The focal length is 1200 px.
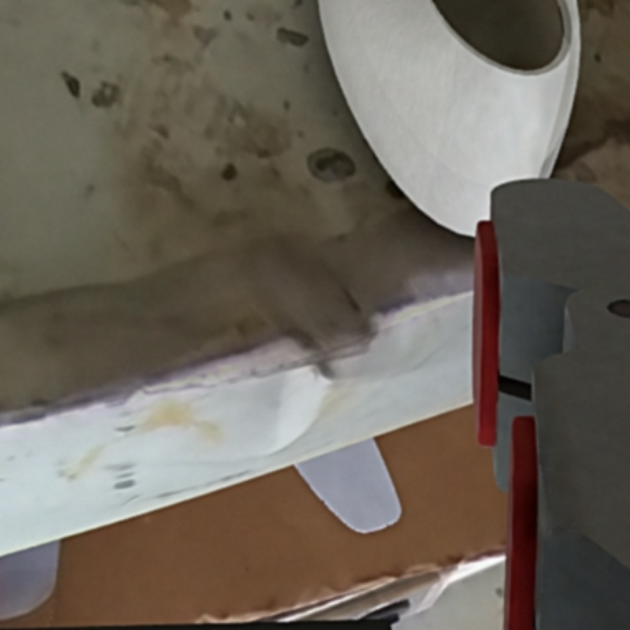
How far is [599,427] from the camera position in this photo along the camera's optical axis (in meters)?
0.126

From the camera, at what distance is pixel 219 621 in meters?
0.551

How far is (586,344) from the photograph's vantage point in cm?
14.4

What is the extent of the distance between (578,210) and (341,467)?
41.6cm

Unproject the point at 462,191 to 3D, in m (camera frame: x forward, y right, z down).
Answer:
(0.312, 0.038, -0.032)

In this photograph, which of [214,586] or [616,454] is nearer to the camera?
[616,454]

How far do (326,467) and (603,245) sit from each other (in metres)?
0.428

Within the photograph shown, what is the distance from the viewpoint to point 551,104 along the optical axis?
29.6 cm

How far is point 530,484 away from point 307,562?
46.0 centimetres

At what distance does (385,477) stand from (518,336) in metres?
0.434

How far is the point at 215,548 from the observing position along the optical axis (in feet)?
1.861

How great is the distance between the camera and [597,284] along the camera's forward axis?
0.165m

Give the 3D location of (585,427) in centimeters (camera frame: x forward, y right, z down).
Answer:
(12.6, 2.7, 1.1)

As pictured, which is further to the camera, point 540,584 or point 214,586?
point 214,586

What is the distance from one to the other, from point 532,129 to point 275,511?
32.5cm

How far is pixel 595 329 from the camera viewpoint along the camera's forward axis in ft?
0.486

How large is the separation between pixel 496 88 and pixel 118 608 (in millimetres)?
341

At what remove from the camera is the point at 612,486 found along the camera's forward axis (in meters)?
0.117

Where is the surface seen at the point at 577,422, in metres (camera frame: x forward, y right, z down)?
(0.128, 0.027, 0.011)

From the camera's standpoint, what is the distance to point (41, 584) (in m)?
0.541
